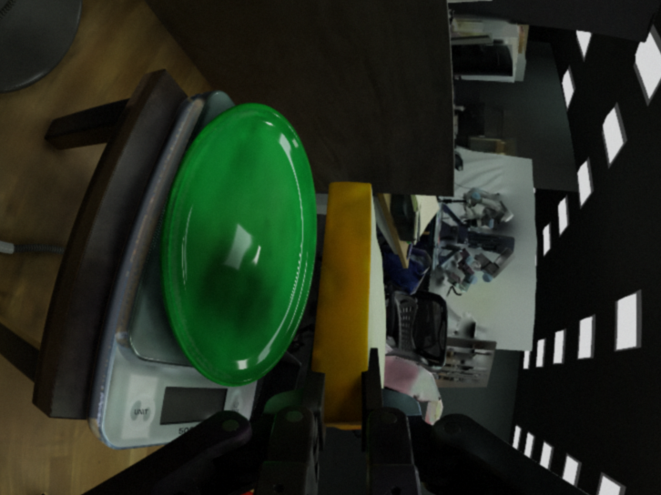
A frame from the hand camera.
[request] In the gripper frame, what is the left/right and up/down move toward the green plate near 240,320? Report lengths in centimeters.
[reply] It's 6.5 cm to the left and 1.5 cm down in the gripper's frame.
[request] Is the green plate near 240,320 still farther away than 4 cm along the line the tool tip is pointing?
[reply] yes
